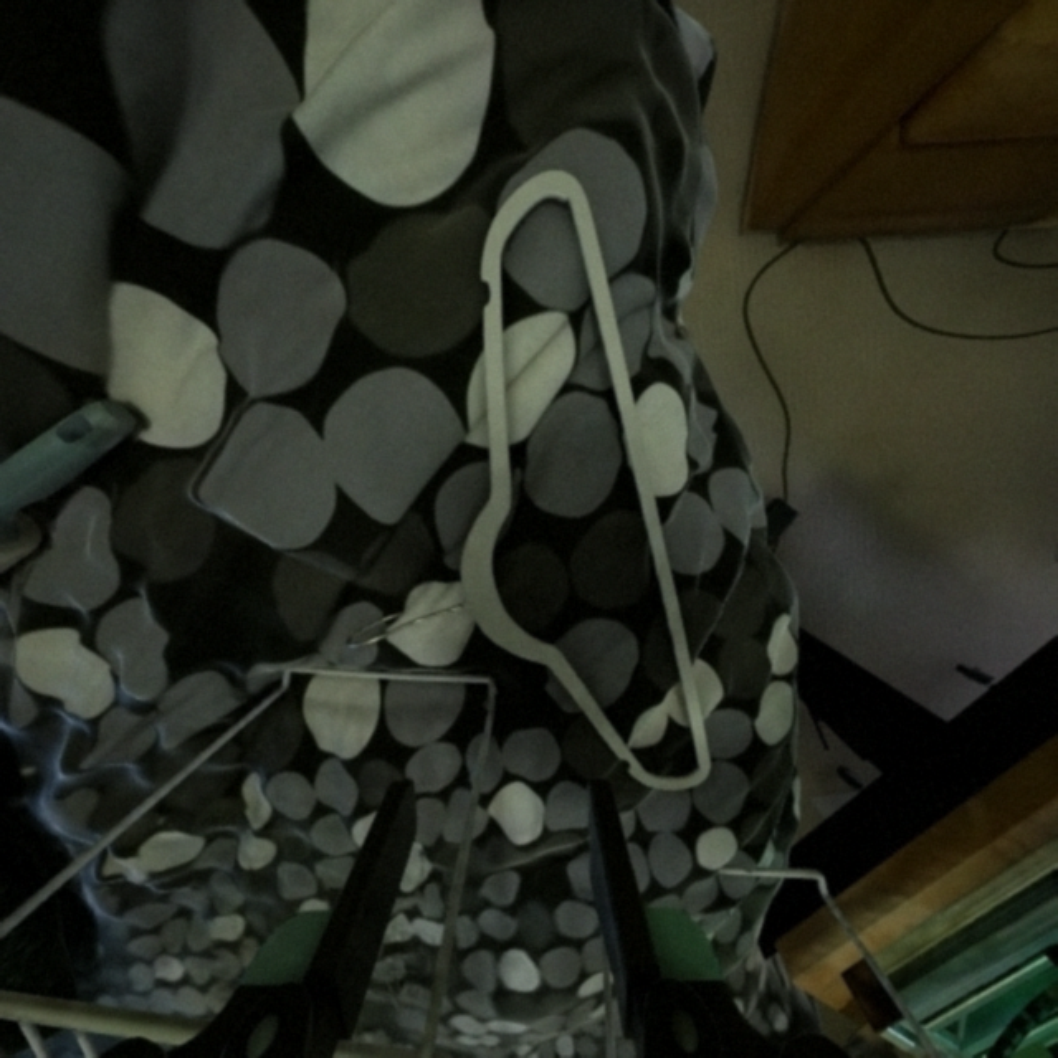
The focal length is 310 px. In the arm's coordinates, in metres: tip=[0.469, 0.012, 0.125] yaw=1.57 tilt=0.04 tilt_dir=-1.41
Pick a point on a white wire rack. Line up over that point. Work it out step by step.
White wire rack: at (7, 926)
Where the gripper would land: (525, 591)
Error right in the picture ≈ -0.254 m
Error up in the picture ≈ -0.124 m
Picture right, in the arm's axes = (cos(yaw), sin(yaw)) = (cos(1.57), sin(1.57)) = (0.001, 1.000)
Picture up, in the arm's axes = (-sin(yaw), cos(yaw)) = (-1.000, 0.001)
Move = error right * picture right + error up * picture up = -0.254 * (0.001, 1.000) + (-0.124) * (-1.000, 0.001) = (0.124, -0.254) m
New position = tip + move = (0.469, 0.012) + (0.124, -0.254) = (0.593, -0.242) m
Length of the move = sqrt(0.124^2 + (-0.254)^2) = 0.283 m
Lined up before moving (within 0.02 m)? 0.283 >= 0.02, so no
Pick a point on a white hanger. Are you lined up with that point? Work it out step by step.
White hanger: at (480, 546)
Where the gripper would land: (525, 591)
Error right in the picture ≈ -0.028 m
Error up in the picture ≈ 0.048 m
Picture right, in the arm's axes = (cos(yaw), sin(yaw)) = (cos(1.57), sin(1.57)) = (0.001, 1.000)
Picture up, in the arm's axes = (-sin(yaw), cos(yaw)) = (-1.000, 0.001)
Move = error right * picture right + error up * picture up = -0.028 * (0.001, 1.000) + 0.048 * (-1.000, 0.001) = (-0.048, -0.028) m
New position = tip + move = (0.469, 0.012) + (-0.048, -0.028) = (0.421, -0.016) m
Length of the move = sqrt((-0.048)^2 + (-0.028)^2) = 0.056 m
Lined up (within 0.02 m)? 0.056 >= 0.02, so no
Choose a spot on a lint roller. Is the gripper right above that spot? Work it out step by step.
Lint roller: at (58, 468)
Where the gripper would land: (525, 591)
Error right in the picture ≈ -0.304 m
Error up in the picture ≈ 0.098 m
Picture right, in the arm's axes = (cos(yaw), sin(yaw)) = (cos(1.57), sin(1.57)) = (0.001, 1.000)
Picture up, in the arm's axes = (-sin(yaw), cos(yaw)) = (-1.000, 0.001)
Move = error right * picture right + error up * picture up = -0.304 * (0.001, 1.000) + 0.098 * (-1.000, 0.001) = (-0.098, -0.304) m
New position = tip + move = (0.469, 0.012) + (-0.098, -0.304) = (0.371, -0.292) m
Length of the move = sqrt((-0.098)^2 + (-0.304)^2) = 0.319 m
Lined up (within 0.02 m)? 0.319 >= 0.02, so no
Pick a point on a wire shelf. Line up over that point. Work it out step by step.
Wire shelf: at (880, 976)
Where the gripper would land: (525, 591)
Error right in the picture ≈ 0.278 m
Error up in the picture ≈ -0.288 m
Picture right, in the arm's axes = (cos(yaw), sin(yaw)) = (cos(1.57), sin(1.57)) = (0.001, 1.000)
Picture up, in the arm's axes = (-sin(yaw), cos(yaw)) = (-1.000, 0.001)
Move = error right * picture right + error up * picture up = 0.278 * (0.001, 1.000) + (-0.288) * (-1.000, 0.001) = (0.288, 0.278) m
New position = tip + move = (0.469, 0.012) + (0.288, 0.278) = (0.757, 0.290) m
Length of the move = sqrt(0.288^2 + 0.278^2) = 0.400 m
Lined up before moving (within 0.02 m)? 0.400 >= 0.02, so no
